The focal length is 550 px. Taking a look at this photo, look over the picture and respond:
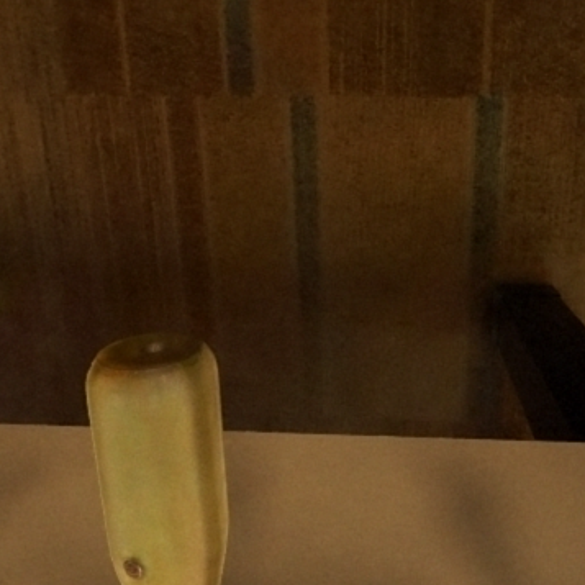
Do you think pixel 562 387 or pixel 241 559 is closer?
pixel 241 559

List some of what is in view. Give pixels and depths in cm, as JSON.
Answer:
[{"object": "foosball rod", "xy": [169, 485], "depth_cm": 15.8}]

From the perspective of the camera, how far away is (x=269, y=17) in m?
0.887

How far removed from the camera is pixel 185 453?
6.21 inches

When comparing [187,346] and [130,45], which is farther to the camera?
[130,45]

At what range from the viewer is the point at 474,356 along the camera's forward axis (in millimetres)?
980

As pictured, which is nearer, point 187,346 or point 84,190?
point 187,346

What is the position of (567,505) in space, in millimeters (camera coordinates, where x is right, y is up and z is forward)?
(186, -141, 345)

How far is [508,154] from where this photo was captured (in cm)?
86.3

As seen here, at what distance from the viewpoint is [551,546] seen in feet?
1.030

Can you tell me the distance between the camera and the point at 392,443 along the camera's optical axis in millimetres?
434

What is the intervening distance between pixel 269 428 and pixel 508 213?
61.9 centimetres

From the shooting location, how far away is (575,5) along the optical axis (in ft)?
2.544

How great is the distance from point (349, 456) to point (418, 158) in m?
0.619

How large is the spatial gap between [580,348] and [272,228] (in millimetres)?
557

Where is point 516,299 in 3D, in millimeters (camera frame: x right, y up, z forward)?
(376, -9, 852)

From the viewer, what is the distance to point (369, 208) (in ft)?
3.093

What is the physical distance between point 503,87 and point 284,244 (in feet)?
1.519
